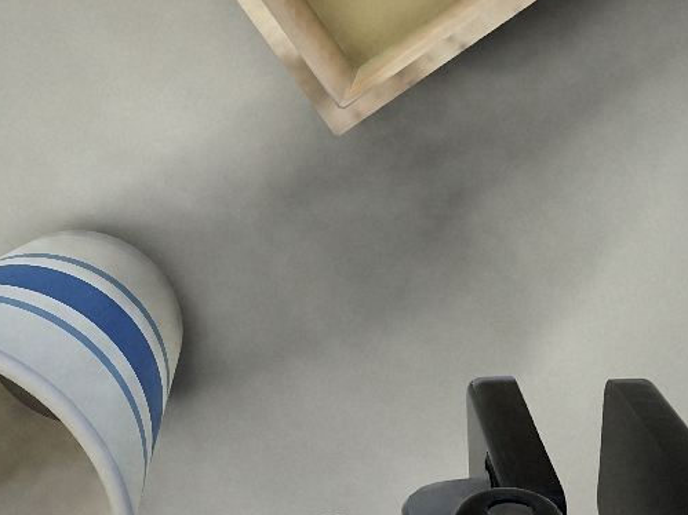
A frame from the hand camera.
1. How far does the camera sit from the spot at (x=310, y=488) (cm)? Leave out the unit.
35.6
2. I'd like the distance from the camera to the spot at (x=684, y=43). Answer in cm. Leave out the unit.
30.7
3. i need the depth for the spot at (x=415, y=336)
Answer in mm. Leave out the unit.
338
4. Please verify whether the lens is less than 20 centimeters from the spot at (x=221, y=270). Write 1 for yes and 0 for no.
0
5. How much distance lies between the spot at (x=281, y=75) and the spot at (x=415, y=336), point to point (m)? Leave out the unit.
0.084
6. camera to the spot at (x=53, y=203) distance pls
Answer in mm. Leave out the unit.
333
